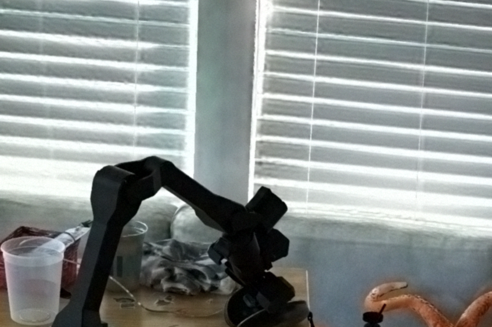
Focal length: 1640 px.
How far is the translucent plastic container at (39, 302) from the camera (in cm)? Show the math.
Real span ≈ 17.0 cm
Opposite edges: (33, 236), (33, 325)
Apparent span = 325 - 236 = 89 px
Depth = focal length × real span / apparent span = 1640 × 17.0 / 89 = 313.3 cm
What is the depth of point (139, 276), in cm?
319.3
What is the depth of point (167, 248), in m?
3.237
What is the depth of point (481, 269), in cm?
405.5
